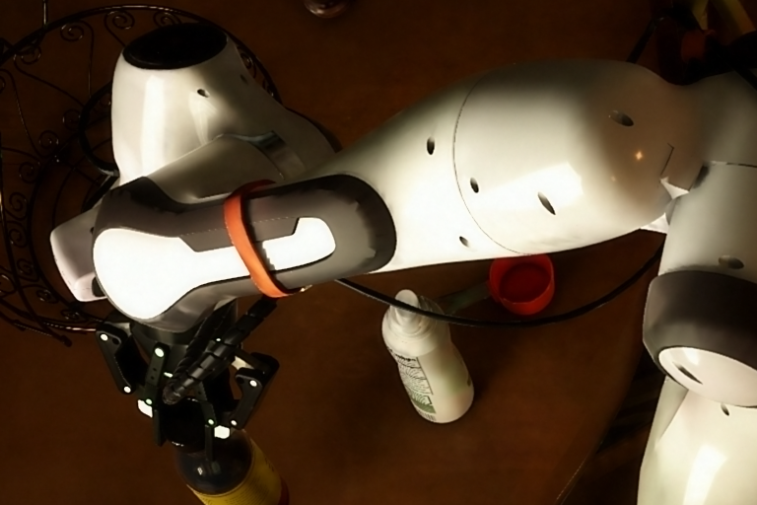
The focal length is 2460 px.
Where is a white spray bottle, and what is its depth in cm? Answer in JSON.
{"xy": [442, 363], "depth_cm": 197.3}
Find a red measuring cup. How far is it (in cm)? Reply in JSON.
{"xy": [505, 285], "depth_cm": 212.1}
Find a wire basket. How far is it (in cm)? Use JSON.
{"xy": [59, 160], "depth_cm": 220.7}
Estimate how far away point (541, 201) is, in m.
1.348
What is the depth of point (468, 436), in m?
2.081
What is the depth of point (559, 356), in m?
2.095
